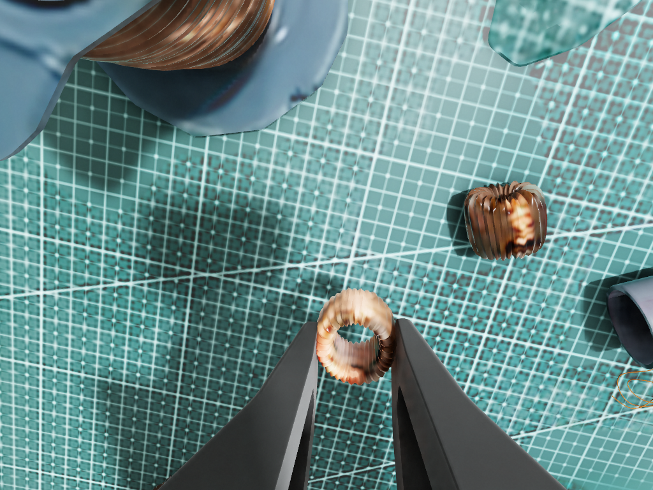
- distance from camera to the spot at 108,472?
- approx. 0.185 meters
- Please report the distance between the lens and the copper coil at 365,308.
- approx. 0.101 meters
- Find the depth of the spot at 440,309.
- approx. 0.155 meters
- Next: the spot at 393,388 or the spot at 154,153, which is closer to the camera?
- the spot at 393,388
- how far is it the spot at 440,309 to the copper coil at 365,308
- approx. 0.062 meters
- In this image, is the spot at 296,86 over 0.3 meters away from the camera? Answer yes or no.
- no
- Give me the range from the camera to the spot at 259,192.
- approx. 0.145 meters
